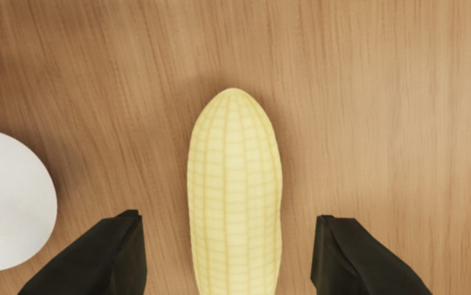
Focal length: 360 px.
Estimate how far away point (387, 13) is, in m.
0.12
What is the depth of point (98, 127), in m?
0.14
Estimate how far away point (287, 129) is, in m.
0.14
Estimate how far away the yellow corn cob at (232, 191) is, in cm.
11.4
